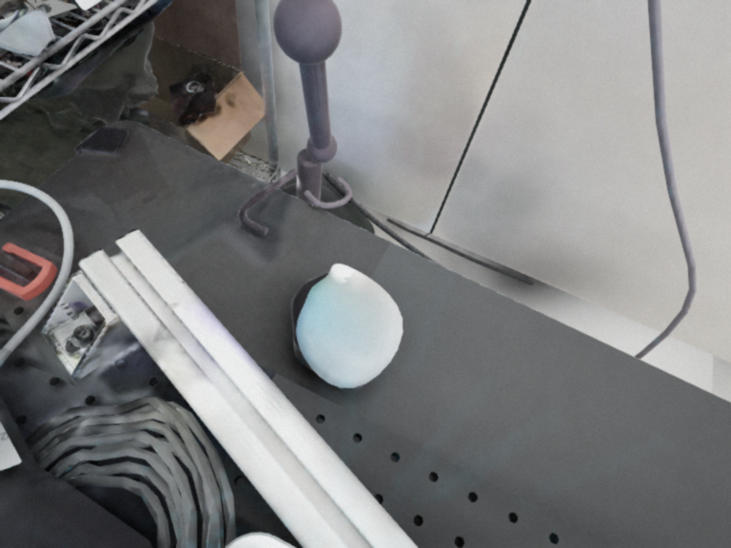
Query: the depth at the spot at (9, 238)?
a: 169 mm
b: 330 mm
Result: b
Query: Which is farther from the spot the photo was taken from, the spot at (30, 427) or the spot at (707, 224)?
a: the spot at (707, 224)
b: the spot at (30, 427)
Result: a
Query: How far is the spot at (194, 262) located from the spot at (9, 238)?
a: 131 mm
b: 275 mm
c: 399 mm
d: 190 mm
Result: a
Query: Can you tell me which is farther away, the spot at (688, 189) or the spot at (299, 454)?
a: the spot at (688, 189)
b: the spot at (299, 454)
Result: a
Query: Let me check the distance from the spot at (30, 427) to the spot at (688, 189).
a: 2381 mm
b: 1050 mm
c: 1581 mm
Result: b
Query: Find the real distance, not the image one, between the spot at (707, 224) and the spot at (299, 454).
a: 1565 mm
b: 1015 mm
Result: b
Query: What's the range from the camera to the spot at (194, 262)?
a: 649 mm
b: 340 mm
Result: b
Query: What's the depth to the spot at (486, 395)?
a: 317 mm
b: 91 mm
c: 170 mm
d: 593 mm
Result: a
